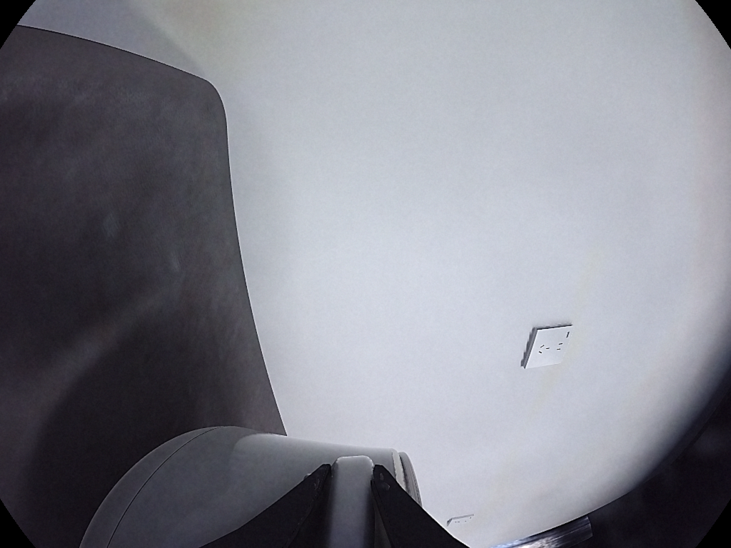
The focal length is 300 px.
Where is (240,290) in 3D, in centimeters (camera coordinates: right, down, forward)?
(-17.0, 2.2, 38.0)

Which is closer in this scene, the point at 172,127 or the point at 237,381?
the point at 172,127

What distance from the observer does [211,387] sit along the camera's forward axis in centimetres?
27.7

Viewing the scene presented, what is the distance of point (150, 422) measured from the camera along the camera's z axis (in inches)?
6.62

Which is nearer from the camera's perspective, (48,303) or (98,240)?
(48,303)

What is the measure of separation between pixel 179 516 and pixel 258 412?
38.2cm

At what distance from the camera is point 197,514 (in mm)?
65

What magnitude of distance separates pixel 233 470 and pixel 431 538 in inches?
3.62

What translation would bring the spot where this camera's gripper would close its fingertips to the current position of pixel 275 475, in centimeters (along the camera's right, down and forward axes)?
(-3.2, 2.1, 2.4)

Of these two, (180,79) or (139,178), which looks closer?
(139,178)

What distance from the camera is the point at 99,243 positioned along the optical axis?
0.136m

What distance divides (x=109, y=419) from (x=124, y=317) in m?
0.073

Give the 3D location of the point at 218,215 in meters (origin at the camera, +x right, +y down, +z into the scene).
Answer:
(-0.172, -0.069, 0.312)

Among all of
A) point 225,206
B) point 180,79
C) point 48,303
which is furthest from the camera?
point 225,206

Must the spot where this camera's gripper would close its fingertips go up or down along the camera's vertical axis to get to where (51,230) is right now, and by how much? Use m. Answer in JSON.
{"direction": "up", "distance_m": 0.083}

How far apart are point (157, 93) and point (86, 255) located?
14.8 centimetres

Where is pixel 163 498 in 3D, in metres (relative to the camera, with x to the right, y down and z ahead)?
(-0.073, 0.081, 0.067)

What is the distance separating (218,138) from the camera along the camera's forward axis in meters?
0.296

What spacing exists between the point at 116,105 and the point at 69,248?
4.13 inches

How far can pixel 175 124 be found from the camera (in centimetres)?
20.9

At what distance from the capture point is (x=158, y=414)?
0.180 metres

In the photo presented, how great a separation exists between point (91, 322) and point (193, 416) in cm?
15.3

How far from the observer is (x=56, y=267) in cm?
9.9

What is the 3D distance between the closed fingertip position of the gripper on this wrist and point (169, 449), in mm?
89

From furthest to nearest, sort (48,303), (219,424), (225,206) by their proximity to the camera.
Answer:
(225,206), (219,424), (48,303)

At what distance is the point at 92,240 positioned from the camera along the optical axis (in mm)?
129

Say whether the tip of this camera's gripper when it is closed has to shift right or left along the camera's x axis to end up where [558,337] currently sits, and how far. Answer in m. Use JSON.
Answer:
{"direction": "right", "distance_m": 0.346}
